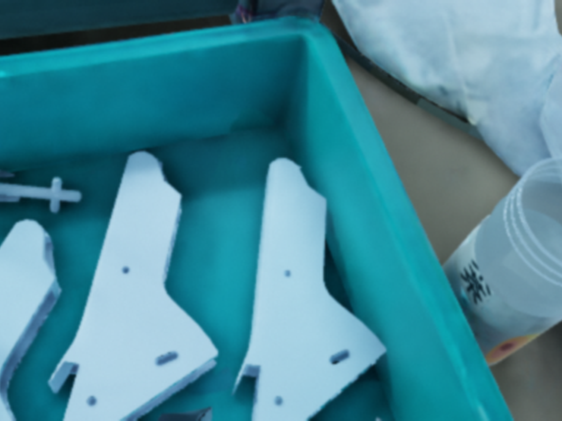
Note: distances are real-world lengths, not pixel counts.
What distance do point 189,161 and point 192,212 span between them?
0.034 meters

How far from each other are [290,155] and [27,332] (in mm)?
178

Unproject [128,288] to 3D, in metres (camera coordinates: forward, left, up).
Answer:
(0.325, 0.075, -0.038)

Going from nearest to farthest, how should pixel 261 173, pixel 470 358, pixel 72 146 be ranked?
1. pixel 470 358
2. pixel 72 146
3. pixel 261 173

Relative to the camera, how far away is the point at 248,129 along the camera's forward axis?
1.336 feet

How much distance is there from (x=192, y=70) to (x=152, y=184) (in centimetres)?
6.4

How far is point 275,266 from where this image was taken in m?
0.343

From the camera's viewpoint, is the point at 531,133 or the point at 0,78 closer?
the point at 0,78

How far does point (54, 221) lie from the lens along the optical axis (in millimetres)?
359

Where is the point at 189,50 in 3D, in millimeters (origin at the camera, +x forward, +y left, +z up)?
(335, 46, 81)

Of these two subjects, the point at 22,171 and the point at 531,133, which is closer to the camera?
the point at 22,171

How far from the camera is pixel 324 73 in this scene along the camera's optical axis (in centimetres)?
34.1

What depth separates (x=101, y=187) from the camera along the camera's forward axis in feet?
1.225

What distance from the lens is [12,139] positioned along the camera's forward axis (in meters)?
0.349

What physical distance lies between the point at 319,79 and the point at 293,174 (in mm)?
56

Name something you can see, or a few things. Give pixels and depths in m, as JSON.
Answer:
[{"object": "white bracket", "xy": [312, 320], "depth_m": 0.332}]

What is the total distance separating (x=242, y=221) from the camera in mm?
376

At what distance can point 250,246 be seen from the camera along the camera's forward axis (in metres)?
0.369
